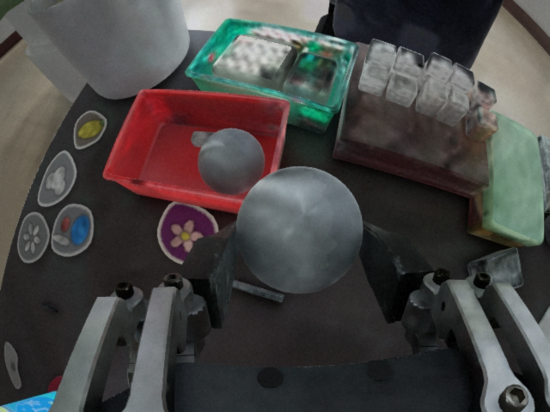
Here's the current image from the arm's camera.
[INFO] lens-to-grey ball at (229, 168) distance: 19.5 cm.
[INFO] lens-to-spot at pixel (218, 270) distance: 8.0 cm.
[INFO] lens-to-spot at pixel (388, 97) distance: 22.3 cm.
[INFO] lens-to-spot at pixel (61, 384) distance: 2.7 cm.
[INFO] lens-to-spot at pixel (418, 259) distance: 8.0 cm.
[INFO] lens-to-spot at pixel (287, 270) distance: 9.7 cm.
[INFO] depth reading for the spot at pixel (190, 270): 7.8 cm.
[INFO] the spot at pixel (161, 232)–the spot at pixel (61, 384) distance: 22.0 cm.
